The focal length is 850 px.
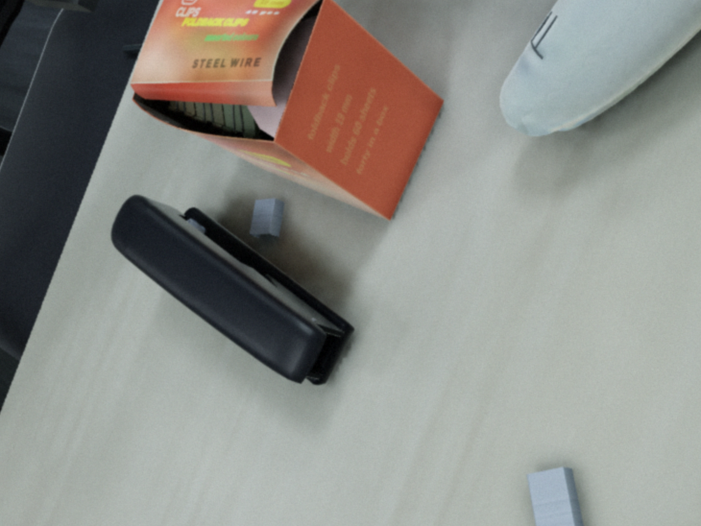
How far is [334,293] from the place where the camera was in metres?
0.34

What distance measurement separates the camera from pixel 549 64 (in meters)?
0.26

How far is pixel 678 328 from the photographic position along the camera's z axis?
0.25m

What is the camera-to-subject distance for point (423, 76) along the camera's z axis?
342 millimetres

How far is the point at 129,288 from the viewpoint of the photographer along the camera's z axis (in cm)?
43.4

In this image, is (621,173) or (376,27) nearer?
(621,173)

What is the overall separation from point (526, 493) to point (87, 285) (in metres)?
0.28

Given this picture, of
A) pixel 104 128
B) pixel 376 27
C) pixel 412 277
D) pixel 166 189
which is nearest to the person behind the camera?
pixel 412 277

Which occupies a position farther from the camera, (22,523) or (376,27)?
(22,523)

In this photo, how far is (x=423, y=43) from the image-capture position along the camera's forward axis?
0.35 meters

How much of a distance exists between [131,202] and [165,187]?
6.9 cm

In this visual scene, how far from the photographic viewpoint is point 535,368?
0.915 feet

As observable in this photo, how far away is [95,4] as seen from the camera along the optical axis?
0.52 metres

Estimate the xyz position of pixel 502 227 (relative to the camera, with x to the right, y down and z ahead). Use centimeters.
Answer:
(5.4, -1.2, 30.0)

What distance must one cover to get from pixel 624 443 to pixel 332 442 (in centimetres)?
11.5

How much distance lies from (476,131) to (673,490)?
0.474 ft

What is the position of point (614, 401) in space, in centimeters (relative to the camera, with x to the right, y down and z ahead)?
(8.1, 4.2, 25.9)
